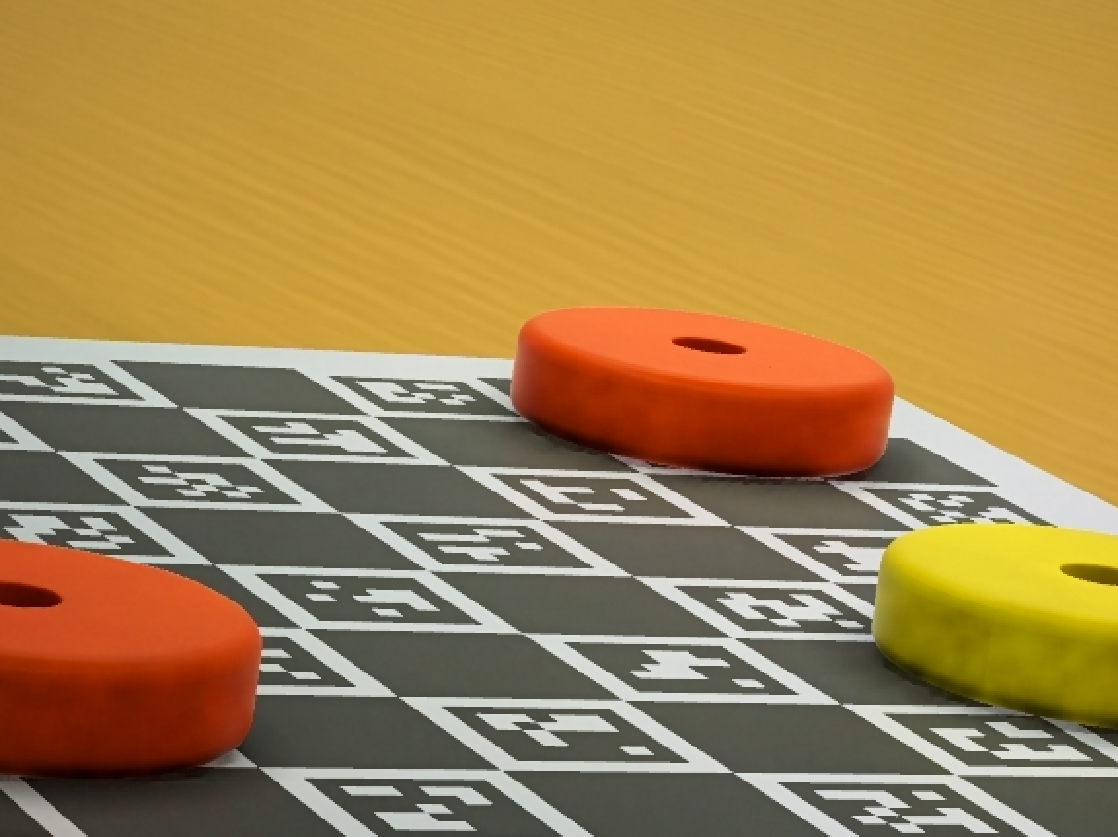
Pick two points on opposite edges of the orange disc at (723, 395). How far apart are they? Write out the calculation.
Physical span ≈ 3.7 cm
Opposite edges: (514, 365), (889, 419)
Span in the image = sqrt((889 - 514)^2 + (419 - 365)^2) = 379 px
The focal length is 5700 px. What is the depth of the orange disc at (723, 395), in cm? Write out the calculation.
Depth = focal length * physical span / span in the image = 5700 * 3.7 / 379 = 55.6 cm
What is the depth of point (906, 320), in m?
0.68
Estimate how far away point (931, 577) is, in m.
0.48
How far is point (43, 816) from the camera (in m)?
0.40
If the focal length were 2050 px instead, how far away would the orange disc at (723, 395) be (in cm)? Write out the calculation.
Depth = focal length * physical span / span in the image = 2050 * 3.7 / 379 = 20.0 cm
